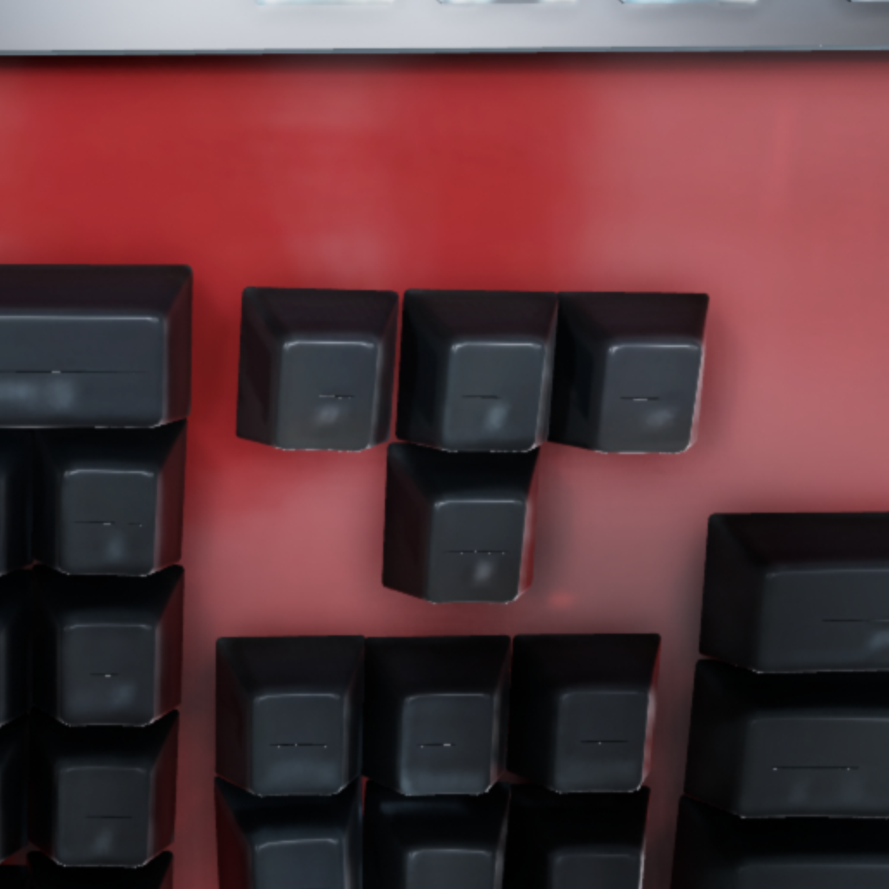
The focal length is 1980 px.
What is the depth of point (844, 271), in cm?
23.4
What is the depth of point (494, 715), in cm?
23.7
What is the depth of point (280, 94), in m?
0.227
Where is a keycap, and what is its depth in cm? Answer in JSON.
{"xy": [781, 587], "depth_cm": 23.3}
